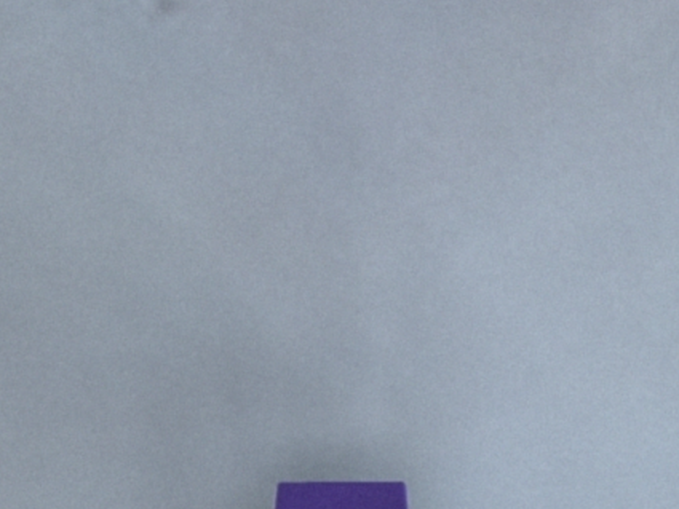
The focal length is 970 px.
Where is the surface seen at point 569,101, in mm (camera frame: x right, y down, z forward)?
(23, -16, 98)

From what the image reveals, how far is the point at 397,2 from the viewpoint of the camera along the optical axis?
0.309 feet

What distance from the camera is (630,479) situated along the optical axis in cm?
12.0

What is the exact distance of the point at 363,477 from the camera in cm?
12.0

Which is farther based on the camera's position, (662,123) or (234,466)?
(234,466)

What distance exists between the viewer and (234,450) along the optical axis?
0.12 m

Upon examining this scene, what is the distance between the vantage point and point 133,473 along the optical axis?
121mm

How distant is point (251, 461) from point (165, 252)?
0.03 m

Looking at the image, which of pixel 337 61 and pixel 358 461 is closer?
pixel 337 61

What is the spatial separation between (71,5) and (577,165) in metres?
0.05

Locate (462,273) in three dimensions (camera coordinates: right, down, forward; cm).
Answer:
(1.4, 0.2, 10.7)

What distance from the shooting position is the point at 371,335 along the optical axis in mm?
111

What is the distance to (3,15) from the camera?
96 millimetres

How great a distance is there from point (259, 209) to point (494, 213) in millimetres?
25

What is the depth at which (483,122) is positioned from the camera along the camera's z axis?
3.91 inches

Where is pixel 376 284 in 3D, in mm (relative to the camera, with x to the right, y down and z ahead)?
(4, 3, 108)

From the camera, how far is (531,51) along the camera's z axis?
96 millimetres
